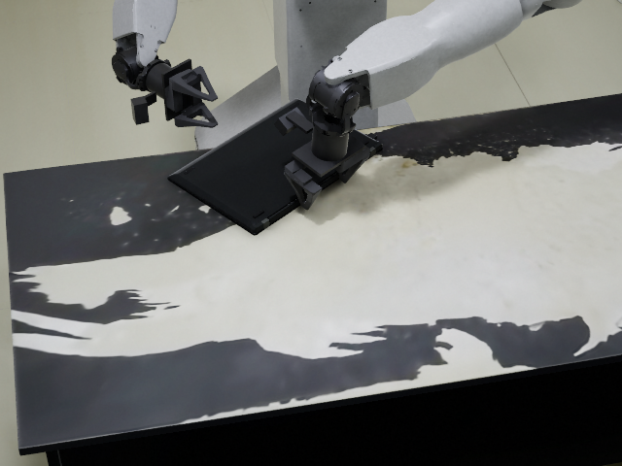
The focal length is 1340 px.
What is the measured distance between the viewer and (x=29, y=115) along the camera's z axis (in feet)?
11.784

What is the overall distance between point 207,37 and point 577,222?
1.956m

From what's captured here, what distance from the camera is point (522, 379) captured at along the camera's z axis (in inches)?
79.16

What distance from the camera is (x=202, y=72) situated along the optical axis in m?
2.365

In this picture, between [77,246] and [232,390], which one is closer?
[232,390]

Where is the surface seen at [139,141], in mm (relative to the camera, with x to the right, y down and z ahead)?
(-448, -240, 3501)

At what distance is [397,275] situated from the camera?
2.049 m

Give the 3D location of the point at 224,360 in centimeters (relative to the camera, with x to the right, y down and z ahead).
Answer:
(-12.4, 18.3, 191.7)

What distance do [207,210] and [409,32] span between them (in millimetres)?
437

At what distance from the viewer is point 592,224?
2.133 meters

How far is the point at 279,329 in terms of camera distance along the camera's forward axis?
1.963 m

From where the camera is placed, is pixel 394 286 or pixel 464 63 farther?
pixel 464 63

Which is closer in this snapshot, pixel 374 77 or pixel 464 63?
pixel 374 77

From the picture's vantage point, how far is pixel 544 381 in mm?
2024

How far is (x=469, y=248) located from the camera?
2095 millimetres

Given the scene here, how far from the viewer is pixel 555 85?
3.672m

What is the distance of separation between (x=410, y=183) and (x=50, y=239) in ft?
1.943

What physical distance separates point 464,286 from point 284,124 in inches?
15.42

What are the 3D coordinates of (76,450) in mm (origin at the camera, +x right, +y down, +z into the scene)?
(-335, 311, 1912)

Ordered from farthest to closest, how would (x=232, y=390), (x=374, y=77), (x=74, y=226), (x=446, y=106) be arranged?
(x=446, y=106) > (x=74, y=226) > (x=374, y=77) > (x=232, y=390)

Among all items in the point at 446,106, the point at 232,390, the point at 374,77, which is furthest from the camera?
the point at 446,106

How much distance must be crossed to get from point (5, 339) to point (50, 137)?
737 mm

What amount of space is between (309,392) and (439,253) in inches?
13.84
